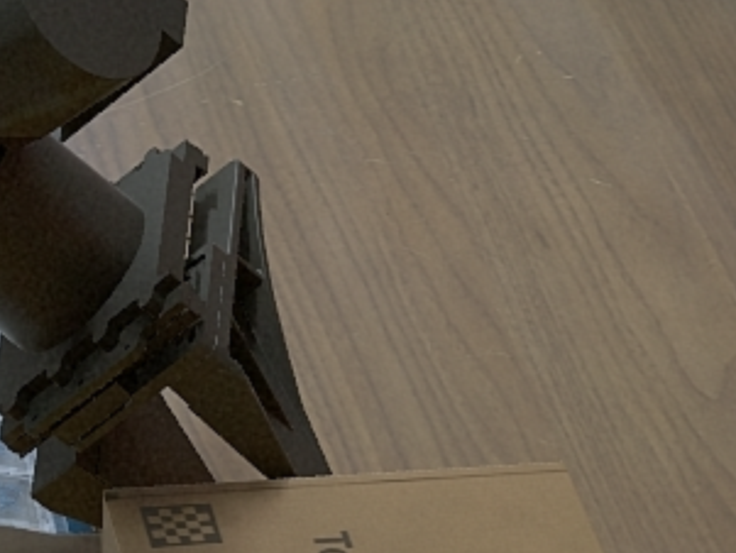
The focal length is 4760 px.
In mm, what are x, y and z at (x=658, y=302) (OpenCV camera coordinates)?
(103, 9, 1681)

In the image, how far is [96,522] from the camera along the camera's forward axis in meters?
1.459

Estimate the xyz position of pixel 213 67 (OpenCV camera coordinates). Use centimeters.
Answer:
(-5.9, -8.0, 182.1)

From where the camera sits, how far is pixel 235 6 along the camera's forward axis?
1.866 m

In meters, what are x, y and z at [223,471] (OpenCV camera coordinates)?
(-0.048, 0.064, 1.573)

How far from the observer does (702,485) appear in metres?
1.578

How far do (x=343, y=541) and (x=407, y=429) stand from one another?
0.621ft

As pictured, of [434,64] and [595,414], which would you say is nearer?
[595,414]

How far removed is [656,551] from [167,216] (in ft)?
0.689

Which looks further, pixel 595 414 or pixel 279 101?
pixel 279 101

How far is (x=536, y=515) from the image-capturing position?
1433 millimetres

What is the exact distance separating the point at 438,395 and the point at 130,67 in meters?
0.281

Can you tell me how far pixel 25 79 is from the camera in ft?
4.479

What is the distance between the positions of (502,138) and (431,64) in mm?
63

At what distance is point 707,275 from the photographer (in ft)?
5.574

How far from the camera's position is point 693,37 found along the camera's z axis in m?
1.859

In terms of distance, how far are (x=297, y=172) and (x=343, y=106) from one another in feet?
0.182

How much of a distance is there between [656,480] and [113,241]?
235 millimetres

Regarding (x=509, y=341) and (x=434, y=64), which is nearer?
(x=509, y=341)

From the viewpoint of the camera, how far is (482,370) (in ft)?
5.366

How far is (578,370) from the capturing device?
5.375 ft
